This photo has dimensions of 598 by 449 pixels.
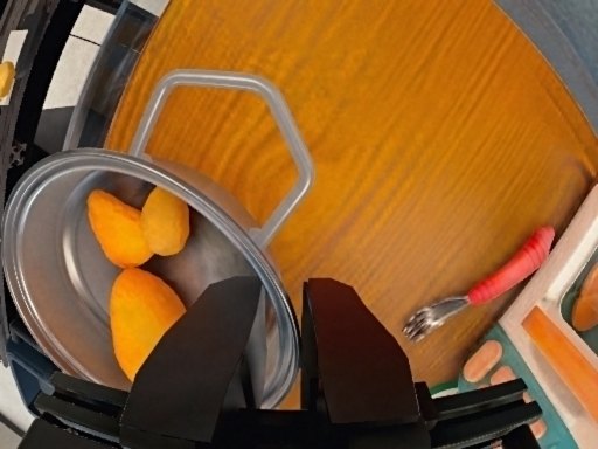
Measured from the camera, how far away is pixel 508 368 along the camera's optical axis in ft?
0.506

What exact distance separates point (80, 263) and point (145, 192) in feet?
0.156

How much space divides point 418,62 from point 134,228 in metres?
0.149

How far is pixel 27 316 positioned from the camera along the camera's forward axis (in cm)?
7.3

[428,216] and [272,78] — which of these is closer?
[272,78]

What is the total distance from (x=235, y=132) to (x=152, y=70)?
2.33 inches

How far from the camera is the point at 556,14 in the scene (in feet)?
0.468

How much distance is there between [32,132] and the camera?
0.173 meters

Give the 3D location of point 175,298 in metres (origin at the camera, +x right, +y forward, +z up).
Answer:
(-0.040, 0.090, -0.024)

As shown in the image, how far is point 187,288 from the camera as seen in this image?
98mm

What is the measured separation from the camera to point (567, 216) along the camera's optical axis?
0.164 meters

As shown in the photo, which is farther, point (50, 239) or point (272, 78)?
point (272, 78)

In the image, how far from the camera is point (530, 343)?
0.152 meters

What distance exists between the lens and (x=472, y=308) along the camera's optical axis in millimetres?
192

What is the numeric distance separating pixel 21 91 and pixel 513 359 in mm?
397

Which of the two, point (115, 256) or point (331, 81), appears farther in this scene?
point (331, 81)

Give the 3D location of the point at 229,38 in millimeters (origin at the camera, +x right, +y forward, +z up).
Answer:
(-35, 129, 93)

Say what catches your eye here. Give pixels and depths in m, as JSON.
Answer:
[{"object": "pink handled fork", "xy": [447, 308], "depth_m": 0.185}]
